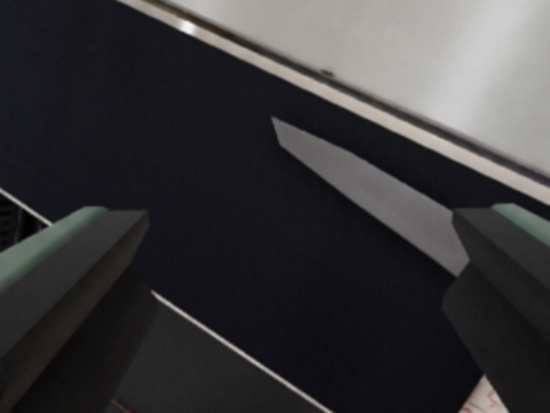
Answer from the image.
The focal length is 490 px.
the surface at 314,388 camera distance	19.1 cm
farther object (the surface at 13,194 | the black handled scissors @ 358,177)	the surface at 13,194
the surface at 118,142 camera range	22.1 cm
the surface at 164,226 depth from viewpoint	21.5 cm
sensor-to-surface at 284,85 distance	18.5 cm
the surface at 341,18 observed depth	17.5 cm
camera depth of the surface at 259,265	19.7 cm
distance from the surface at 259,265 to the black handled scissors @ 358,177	5.6 cm
